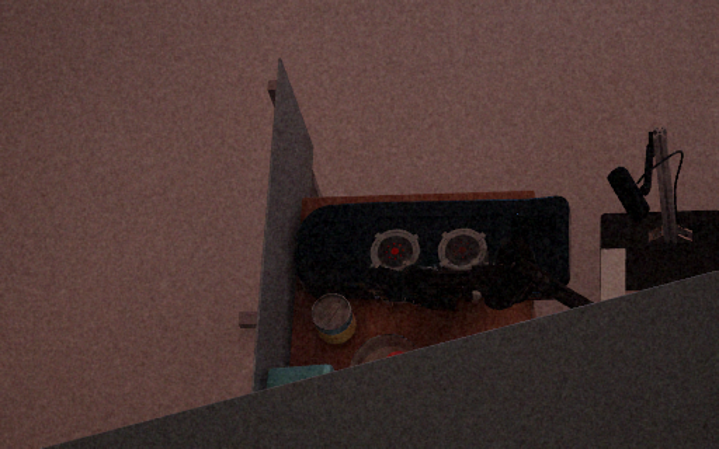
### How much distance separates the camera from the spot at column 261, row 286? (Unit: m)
3.64 meters.

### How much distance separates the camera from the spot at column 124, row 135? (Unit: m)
4.92 meters.

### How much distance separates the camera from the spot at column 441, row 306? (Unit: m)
3.75 meters.

